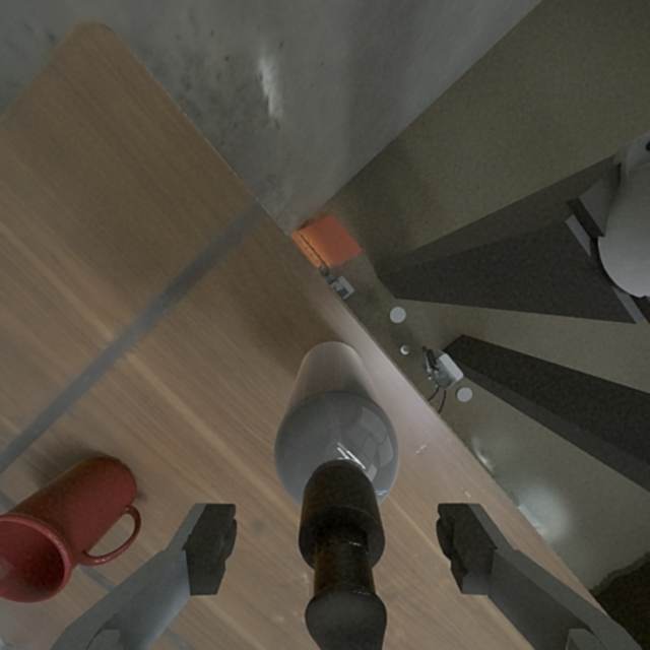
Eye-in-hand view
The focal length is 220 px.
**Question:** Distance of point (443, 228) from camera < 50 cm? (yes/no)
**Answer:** no

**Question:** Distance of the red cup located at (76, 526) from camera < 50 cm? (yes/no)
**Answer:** yes

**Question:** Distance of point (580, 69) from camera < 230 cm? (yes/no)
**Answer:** yes

